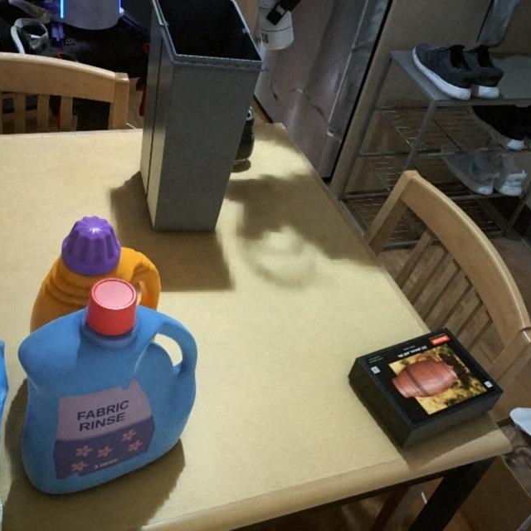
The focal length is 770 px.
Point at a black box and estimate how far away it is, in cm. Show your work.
Pixel: (435, 401)
Edge pixels: (406, 341), (444, 428)
Apparent span = √((444 − 406)² + (428 − 341)²) = 95 px
Physical span ≈ 15.2 cm
Distance = focal length × physical span / apparent span = 770 × 15.2 / 95 = 123.2 cm
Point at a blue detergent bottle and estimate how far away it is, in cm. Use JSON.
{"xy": [92, 402], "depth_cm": 86.8}
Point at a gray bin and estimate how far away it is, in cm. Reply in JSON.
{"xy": [180, 133], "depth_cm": 124.4}
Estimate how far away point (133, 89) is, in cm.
319.9
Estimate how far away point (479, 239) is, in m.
1.409
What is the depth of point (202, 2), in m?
1.314
